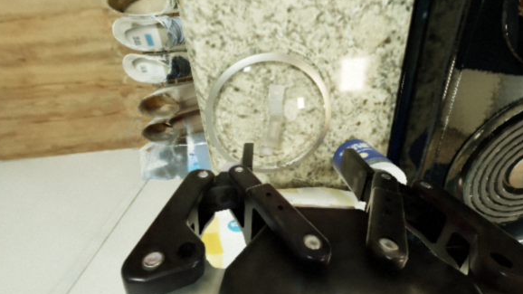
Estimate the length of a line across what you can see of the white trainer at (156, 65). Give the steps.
Real size ≈ 8.0 cm
Edges: (156, 53), (158, 82)
Apparent size = √((158 - 156)² + (82 - 53)²) = 29 px
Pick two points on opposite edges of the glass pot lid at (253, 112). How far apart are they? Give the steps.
Real size ≈ 17.4 cm
Edges: (205, 112), (331, 112)
Apparent size = 331 - 205 = 126 px
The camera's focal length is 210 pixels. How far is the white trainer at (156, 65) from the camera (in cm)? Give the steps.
Distance = focal length · real size / apparent size = 210 · 8.0 / 29 = 57.9 cm
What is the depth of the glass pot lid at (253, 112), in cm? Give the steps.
Distance = focal length · real size / apparent size = 210 · 17.4 / 126 = 29.0 cm
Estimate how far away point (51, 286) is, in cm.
52.1
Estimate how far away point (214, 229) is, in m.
0.305
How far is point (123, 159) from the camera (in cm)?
110.0
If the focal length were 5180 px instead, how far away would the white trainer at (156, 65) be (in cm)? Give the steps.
Distance = focal length · real size / apparent size = 5180 · 8.0 / 29 = 1429.0 cm
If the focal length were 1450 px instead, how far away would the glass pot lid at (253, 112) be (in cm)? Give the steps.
Distance = focal length · real size / apparent size = 1450 · 17.4 / 126 = 200.2 cm
